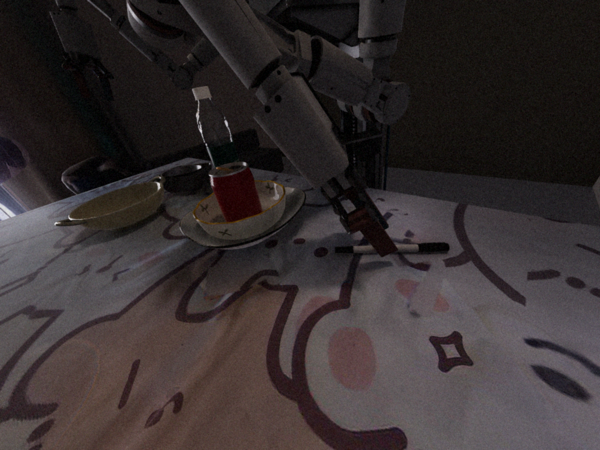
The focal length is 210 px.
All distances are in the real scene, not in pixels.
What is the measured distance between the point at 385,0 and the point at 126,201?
0.647 meters

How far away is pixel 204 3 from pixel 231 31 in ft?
0.077

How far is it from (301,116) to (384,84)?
0.825 feet

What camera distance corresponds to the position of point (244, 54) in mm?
164

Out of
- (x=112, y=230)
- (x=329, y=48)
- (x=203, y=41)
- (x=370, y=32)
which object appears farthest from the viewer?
(x=203, y=41)

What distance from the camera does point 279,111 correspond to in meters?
0.162

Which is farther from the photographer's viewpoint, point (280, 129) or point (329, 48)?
point (329, 48)

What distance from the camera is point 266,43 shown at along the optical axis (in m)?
0.165

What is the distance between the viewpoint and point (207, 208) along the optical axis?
368 millimetres

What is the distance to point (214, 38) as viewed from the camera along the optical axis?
16.5cm

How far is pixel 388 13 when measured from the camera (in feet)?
0.992

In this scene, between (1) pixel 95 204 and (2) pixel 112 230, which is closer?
(2) pixel 112 230

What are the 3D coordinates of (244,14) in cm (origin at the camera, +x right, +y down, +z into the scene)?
(-4.1, -15.5, 15.6)

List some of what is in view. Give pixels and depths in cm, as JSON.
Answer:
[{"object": "cream bowl", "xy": [110, 214], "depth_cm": 39.3}, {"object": "clear green-labelled bottle", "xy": [207, 113], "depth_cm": 41.9}, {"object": "black white marker pen", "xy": [433, 245], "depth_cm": 25.7}, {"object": "white bowl", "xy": [270, 201], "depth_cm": 39.3}, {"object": "red drink can", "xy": [227, 179], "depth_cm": 29.6}, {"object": "dark container", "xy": [180, 187], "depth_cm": 56.6}]

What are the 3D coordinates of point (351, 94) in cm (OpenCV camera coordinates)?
(7.3, -18.6, 30.2)

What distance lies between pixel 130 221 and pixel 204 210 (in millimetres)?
194

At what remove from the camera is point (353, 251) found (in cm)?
27.6

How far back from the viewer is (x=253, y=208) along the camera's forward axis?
33.2 cm
